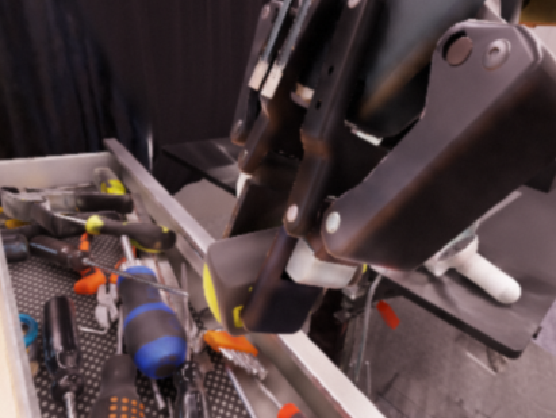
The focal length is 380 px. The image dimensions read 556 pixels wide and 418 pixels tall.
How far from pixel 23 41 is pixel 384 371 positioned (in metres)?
1.452

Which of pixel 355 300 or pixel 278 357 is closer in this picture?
pixel 278 357

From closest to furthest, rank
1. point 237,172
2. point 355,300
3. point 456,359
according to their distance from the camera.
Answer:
point 355,300
point 237,172
point 456,359

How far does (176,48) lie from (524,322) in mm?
1865

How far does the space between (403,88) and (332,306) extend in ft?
2.067

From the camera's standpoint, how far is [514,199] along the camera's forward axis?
72.3 cm

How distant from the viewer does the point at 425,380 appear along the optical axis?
1.192 meters

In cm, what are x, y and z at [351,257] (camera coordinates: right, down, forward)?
(1.7, 1.1, 8.7)

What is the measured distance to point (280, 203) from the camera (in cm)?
15.0

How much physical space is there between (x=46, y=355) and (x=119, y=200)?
0.740ft

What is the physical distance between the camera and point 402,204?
0.075 m

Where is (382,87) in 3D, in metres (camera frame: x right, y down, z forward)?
(0.026, -0.030, 0.094)

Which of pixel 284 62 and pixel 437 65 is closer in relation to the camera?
pixel 437 65

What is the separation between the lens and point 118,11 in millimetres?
1532

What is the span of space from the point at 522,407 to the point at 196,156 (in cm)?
125.6

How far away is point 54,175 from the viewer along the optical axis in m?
0.574

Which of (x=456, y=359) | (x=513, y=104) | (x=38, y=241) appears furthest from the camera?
(x=456, y=359)

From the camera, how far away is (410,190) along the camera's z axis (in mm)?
72

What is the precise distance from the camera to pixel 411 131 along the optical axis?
0.075 meters

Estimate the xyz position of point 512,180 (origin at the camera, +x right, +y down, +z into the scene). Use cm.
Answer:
(5.0, -0.6, 7.5)

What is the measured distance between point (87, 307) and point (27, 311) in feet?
0.147

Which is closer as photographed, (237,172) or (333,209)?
(333,209)

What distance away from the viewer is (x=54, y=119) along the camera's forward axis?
1305 millimetres
